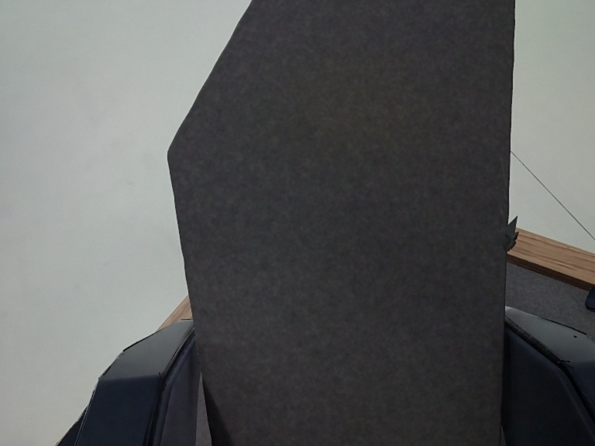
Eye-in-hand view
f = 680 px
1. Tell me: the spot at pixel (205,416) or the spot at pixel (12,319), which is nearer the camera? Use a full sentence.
Between the spot at pixel (205,416) and the spot at pixel (12,319), the one closer to the camera is the spot at pixel (205,416).
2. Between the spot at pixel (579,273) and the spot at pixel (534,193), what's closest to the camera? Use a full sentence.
When the spot at pixel (579,273) and the spot at pixel (534,193) are compared by distance to the camera, the closer is the spot at pixel (579,273).
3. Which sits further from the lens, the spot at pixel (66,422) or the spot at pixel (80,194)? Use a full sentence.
Between the spot at pixel (80,194) and the spot at pixel (66,422), the object deeper in the scene is the spot at pixel (80,194).
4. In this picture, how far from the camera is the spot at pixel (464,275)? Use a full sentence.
From where the picture was taken, the spot at pixel (464,275) is about 3.5 in away.
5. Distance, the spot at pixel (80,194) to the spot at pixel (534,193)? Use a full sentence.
The distance separating the spot at pixel (80,194) and the spot at pixel (534,193) is roughly 8.9 in.
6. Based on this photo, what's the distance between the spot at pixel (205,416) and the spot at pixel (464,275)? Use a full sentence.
The spot at pixel (205,416) and the spot at pixel (464,275) are 2.7 in apart.
